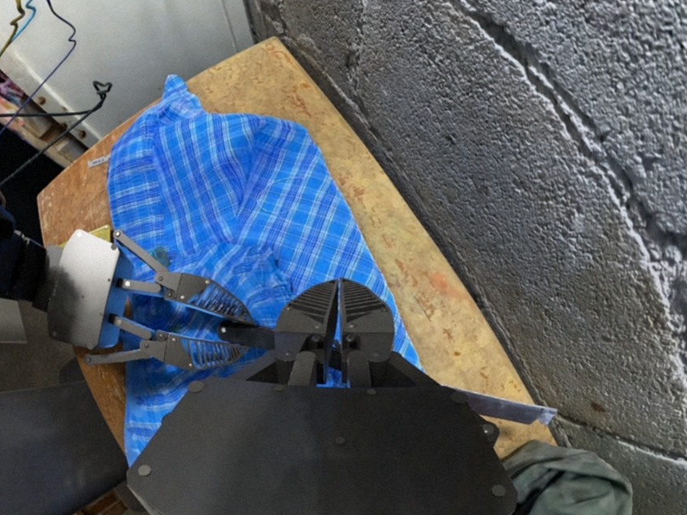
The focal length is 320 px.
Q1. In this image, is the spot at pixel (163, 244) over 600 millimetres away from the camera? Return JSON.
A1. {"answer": false}

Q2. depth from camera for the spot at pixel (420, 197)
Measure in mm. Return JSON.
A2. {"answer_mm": 324}

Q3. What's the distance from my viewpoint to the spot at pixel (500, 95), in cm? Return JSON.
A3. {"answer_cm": 15}

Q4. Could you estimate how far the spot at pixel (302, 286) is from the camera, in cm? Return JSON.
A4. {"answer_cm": 31}

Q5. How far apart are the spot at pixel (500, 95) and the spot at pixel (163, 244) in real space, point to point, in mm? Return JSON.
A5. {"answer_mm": 329}

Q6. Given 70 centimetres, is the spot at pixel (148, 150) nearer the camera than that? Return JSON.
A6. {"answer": true}

